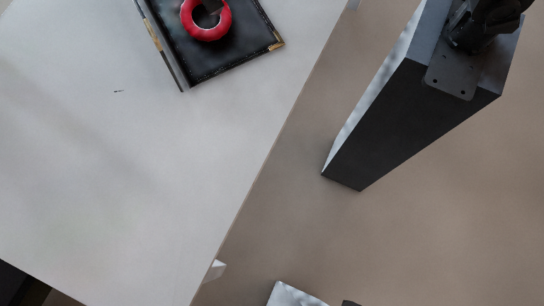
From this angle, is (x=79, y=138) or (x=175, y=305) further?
(x=79, y=138)

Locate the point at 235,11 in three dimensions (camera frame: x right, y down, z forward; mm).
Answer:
(-55, -214, 588)

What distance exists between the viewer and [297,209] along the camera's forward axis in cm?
125.6

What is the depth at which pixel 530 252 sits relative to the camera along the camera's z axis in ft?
4.078

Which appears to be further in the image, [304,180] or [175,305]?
[304,180]

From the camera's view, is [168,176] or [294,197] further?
[294,197]

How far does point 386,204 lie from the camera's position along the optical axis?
4.165 ft

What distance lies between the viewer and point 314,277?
1.201m

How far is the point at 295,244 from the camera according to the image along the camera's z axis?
1226 mm

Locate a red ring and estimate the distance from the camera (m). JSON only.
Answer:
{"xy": [207, 35], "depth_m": 0.558}

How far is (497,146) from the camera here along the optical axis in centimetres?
133.6

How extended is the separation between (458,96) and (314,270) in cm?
81.9

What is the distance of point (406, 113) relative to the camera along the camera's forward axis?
2.246 feet

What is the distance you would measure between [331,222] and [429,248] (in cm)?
31.9

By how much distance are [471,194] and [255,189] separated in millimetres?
715

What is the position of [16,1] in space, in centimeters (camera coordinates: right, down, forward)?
(-38.4, -22.7, 58.5)

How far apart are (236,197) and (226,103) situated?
0.135m

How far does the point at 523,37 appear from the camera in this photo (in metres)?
1.456
